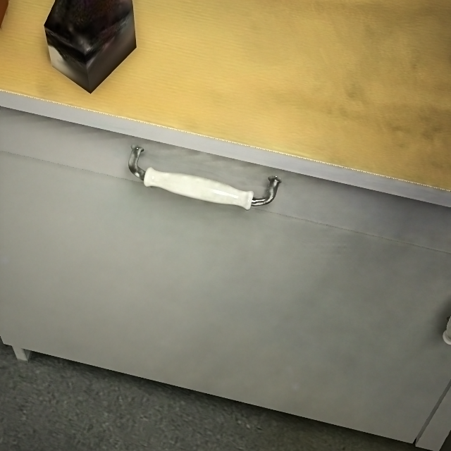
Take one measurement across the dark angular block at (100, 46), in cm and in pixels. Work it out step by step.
Physical span ≈ 8.0 cm
Endpoints: (47, 46), (136, 46)
Span in pixels = 136 - 47 = 89 px
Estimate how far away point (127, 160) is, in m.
1.152
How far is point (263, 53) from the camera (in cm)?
106.9
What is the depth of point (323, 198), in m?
1.125
